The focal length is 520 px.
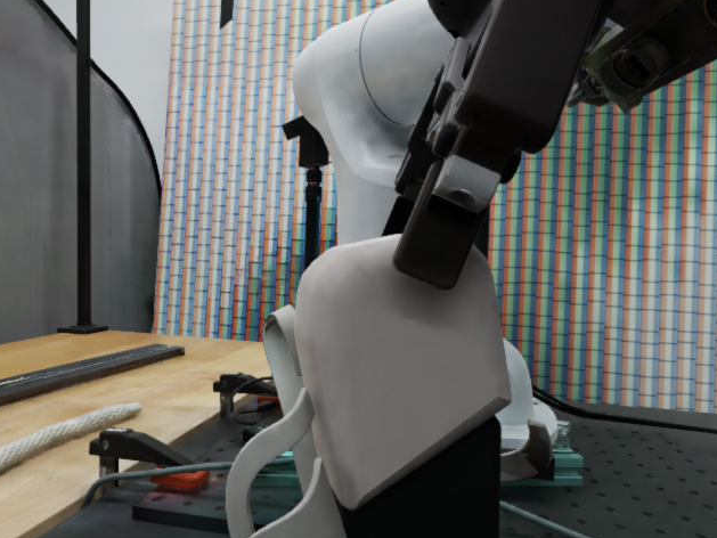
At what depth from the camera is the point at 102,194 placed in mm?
1421

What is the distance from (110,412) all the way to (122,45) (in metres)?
1.567

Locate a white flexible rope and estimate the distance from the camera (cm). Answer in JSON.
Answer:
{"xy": [0, 463], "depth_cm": 45.6}

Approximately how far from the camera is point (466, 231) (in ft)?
0.545

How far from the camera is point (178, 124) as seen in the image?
4.908 ft

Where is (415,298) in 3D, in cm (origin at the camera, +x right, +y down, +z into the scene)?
(2.1, 1.1, 18.7)

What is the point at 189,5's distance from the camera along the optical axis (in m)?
1.505

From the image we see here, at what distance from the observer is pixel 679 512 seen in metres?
0.386

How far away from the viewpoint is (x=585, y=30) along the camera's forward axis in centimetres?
14.3

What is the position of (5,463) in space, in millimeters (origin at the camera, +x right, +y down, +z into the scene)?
(-317, 174, 462)

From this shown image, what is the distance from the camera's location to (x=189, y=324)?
146.2 cm

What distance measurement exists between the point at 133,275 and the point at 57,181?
36.8 centimetres

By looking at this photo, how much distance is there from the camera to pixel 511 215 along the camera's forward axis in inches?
51.33

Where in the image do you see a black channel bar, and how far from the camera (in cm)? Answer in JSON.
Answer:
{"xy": [106, 364], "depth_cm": 81.9}

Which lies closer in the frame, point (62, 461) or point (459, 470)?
point (459, 470)

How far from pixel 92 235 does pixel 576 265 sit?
126.5cm

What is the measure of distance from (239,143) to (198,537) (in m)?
1.250

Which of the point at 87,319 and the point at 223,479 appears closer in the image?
the point at 223,479
